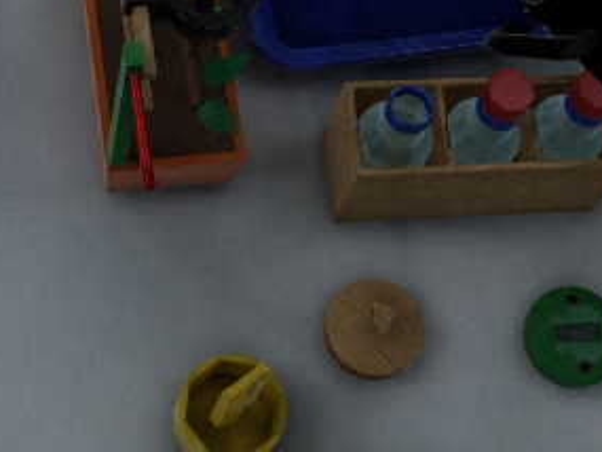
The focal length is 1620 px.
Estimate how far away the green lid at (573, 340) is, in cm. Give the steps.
Real size ≈ 6.6 cm
Endpoints: (573, 287), (573, 388)
Apparent size = 388 - 287 = 101 px
Depth = focal length × real size / apparent size = 1620 × 6.6 / 101 = 105.9 cm
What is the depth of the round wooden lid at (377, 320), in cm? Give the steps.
Real size ≈ 6.5 cm
Endpoints: (350, 375), (395, 285)
Apparent size = √((395 - 350)² + (375 - 285)²) = 101 px
Depth = focal length × real size / apparent size = 1620 × 6.5 / 101 = 104.3 cm
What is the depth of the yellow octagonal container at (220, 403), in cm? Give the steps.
Real size ≈ 6.6 cm
Endpoints: (177, 403), (287, 403)
Apparent size = 287 - 177 = 110 px
Depth = focal length × real size / apparent size = 1620 × 6.6 / 110 = 97.2 cm
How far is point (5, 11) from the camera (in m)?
1.11
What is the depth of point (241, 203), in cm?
107.0
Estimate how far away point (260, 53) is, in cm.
109.2
